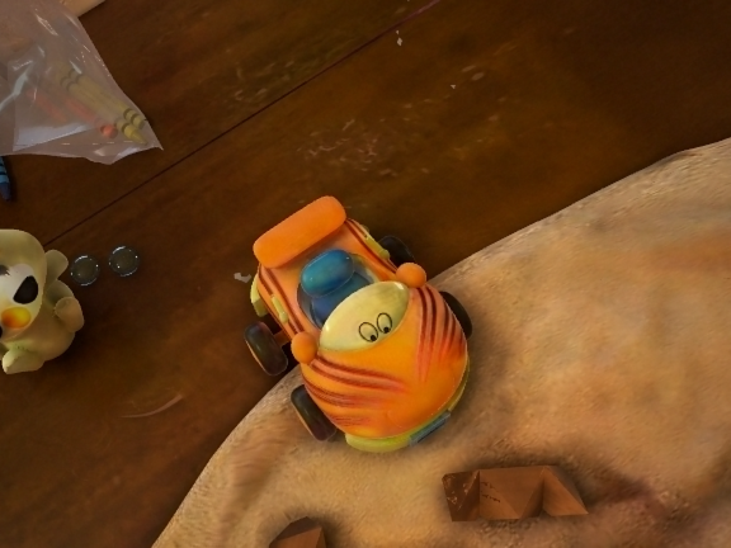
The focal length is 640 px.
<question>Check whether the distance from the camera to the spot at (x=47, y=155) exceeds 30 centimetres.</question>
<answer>yes</answer>
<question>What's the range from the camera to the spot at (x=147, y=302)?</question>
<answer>36.2 centimetres</answer>
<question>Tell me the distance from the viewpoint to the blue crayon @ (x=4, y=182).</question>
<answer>38.4 centimetres</answer>
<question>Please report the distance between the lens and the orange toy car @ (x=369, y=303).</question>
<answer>28.7 centimetres</answer>
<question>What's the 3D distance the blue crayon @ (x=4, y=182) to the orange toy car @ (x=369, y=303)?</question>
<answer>25.5 centimetres</answer>
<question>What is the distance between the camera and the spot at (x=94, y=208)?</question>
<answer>38.5 centimetres</answer>
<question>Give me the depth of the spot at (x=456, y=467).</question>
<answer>32.1 centimetres</answer>
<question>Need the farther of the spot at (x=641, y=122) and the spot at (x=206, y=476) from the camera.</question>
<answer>the spot at (x=641, y=122)</answer>
